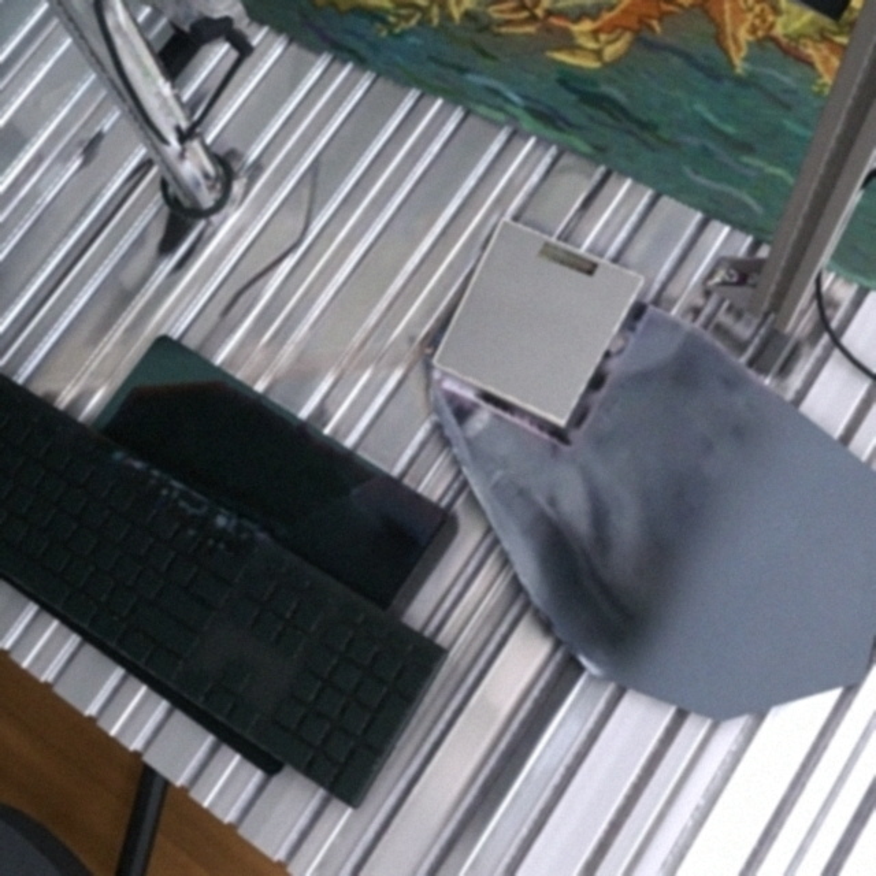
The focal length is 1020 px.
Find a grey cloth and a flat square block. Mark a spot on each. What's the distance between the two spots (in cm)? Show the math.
Grey cloth: at (708, 471), depth ≈ 67.7 cm
Flat square block: at (546, 292), depth ≈ 72.0 cm
Gap in the image plane ≈ 16.3 cm
Depth gap = 72.0 − 67.7 = 4.3 cm
Distance = √(gap in the image plane² + depth gap²) = √(16.3² + 4.3²) = 16.9 cm
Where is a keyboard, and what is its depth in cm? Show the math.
Location: (65, 505)
Edge pixels: (135, 662), (227, 513)
Span in the image = √((227 − 135)² + (662 − 513)²) = 175 px
Actual span ≈ 11.4 cm
Distance = focal length × actual span ÷ span in the image = 1020 × 11.4 ÷ 175 = 66.4 cm
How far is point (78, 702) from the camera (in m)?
0.685
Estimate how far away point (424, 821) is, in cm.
64.4
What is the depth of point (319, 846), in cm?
64.6
